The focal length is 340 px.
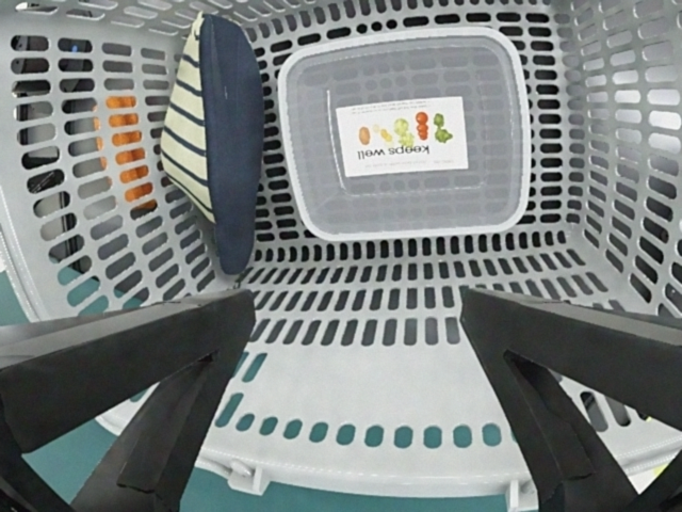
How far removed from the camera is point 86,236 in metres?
0.20

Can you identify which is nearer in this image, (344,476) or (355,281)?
(344,476)

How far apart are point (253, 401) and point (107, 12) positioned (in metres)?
0.30

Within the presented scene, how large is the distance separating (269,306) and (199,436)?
24.5cm

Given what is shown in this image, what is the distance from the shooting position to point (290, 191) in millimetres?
350

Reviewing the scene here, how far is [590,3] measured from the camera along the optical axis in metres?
0.17

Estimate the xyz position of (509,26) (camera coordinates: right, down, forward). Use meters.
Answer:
(0.154, -0.209, 0.238)

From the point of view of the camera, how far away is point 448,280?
0.29m

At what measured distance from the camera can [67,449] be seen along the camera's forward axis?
0.26 m

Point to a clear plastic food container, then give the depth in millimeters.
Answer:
[416,162], 238 millimeters

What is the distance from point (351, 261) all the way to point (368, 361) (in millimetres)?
141

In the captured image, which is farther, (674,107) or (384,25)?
(384,25)

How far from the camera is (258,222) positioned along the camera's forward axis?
0.39 meters

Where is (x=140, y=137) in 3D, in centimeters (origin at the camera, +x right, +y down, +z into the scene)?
(-24.9, -14.7, 35.9)

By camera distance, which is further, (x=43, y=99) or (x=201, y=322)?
(x=43, y=99)

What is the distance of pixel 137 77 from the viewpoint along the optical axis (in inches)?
9.11

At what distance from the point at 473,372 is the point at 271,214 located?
0.854ft

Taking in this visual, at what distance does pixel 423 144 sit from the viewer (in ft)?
0.76

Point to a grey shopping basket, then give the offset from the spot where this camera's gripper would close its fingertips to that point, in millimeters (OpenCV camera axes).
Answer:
[364, 376], offset (10, 66, 123)
